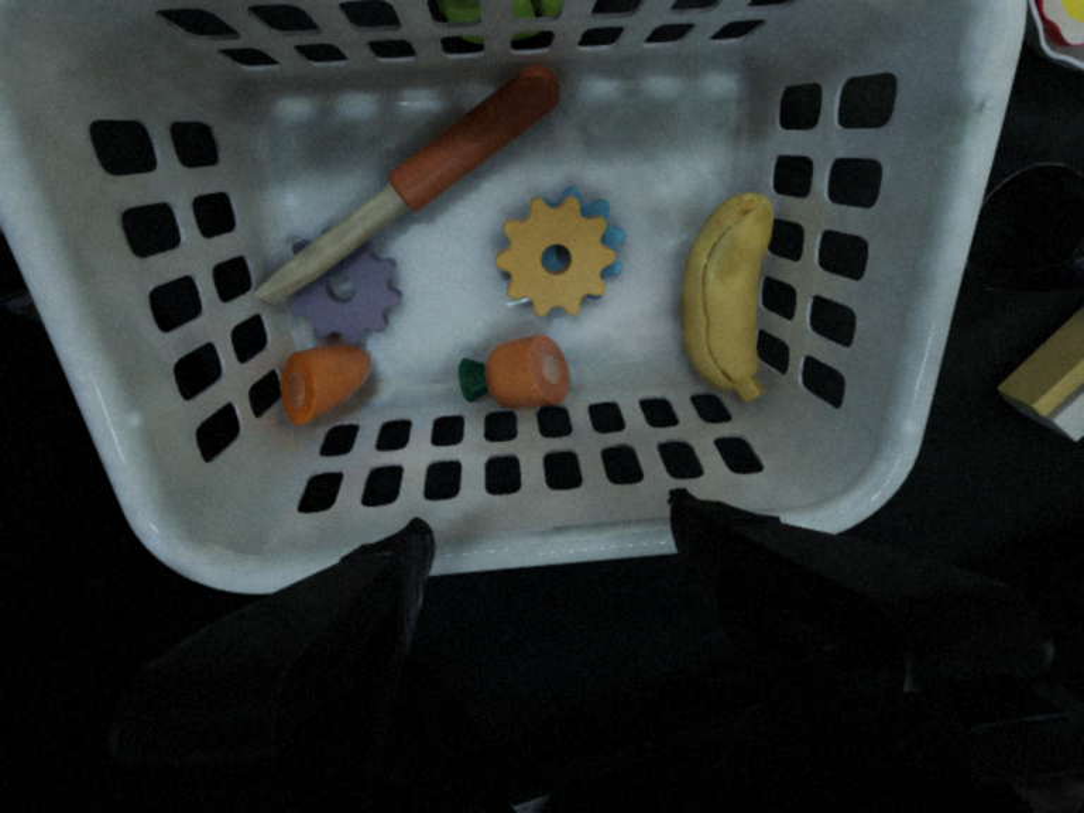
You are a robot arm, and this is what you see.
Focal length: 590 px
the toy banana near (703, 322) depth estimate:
26.3 cm
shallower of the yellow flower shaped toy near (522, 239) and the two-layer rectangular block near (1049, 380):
The yellow flower shaped toy
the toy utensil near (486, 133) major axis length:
15.1 cm
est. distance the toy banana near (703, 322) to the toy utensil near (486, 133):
12.2 cm
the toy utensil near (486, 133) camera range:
23.2 cm
